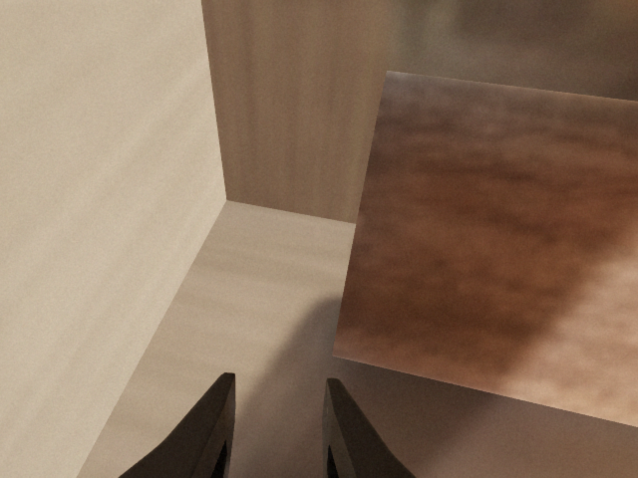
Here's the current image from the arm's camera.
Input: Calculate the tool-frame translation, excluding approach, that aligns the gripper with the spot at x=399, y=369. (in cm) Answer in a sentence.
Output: To line the gripper up with the spot at x=399, y=369 in its own frame, it should move 3.8cm right and 2.0cm down.
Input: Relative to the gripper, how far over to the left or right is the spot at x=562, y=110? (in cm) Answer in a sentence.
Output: The left/right gap between the gripper fingers and the spot at x=562, y=110 measures 7.7cm right.
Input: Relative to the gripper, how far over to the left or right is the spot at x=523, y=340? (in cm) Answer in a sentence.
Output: The left/right gap between the gripper fingers and the spot at x=523, y=340 measures 6.4cm right.
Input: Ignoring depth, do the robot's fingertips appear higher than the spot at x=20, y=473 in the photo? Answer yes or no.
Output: Yes.
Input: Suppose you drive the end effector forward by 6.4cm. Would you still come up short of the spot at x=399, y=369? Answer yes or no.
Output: no
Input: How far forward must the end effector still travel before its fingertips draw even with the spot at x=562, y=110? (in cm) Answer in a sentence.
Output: Projected onto the approach axis, the distance from the fingertips to the spot at x=562, y=110 comes to 4.6cm.
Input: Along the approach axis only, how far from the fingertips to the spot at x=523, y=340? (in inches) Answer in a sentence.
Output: Depth-wise, along the approach, the spot at x=523, y=340 lies in front of the fingers by 0.5in.
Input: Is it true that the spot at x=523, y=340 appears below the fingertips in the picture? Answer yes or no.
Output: No.
